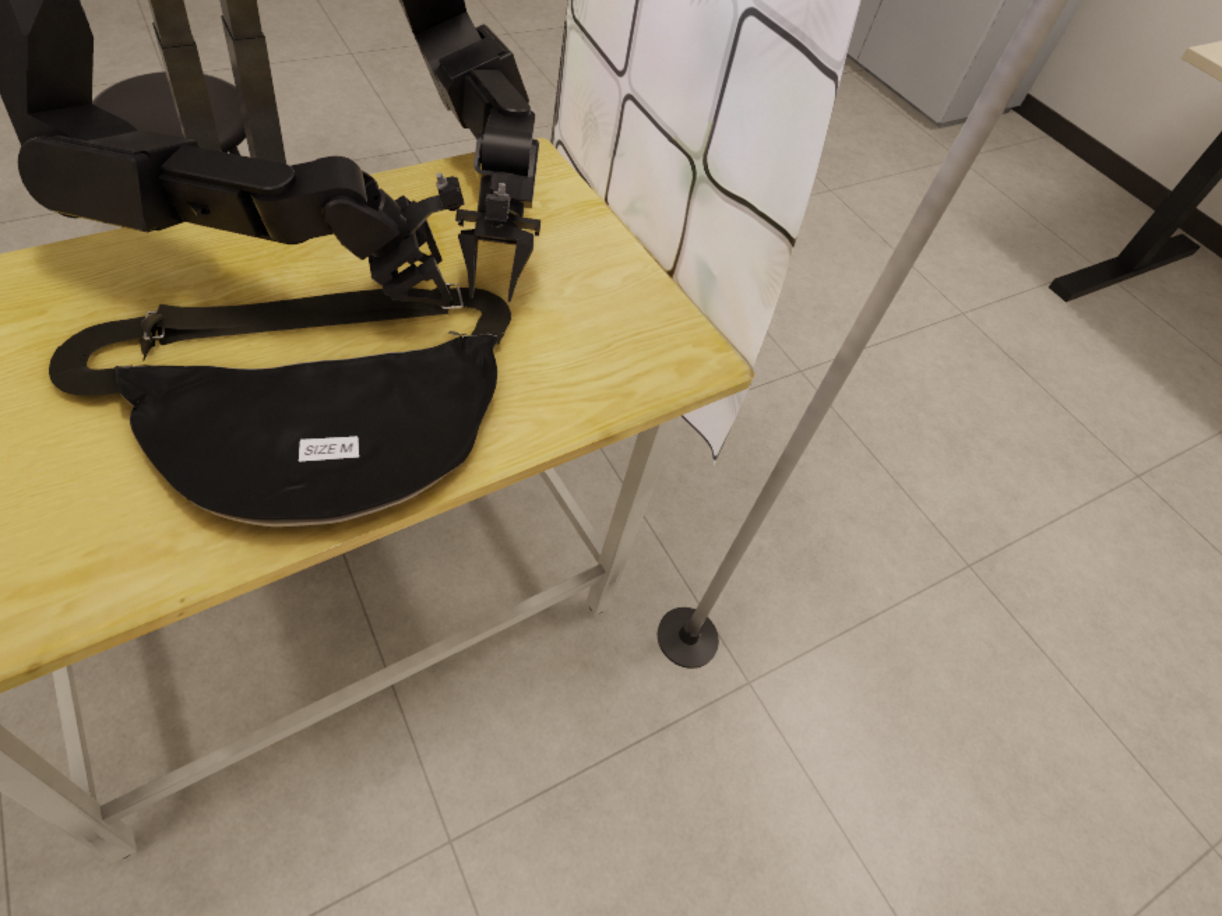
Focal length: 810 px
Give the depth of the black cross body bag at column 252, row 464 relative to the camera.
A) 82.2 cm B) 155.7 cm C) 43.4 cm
A
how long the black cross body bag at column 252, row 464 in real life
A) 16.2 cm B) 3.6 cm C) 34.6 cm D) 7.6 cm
C
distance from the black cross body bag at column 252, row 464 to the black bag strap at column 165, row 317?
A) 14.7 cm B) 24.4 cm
B
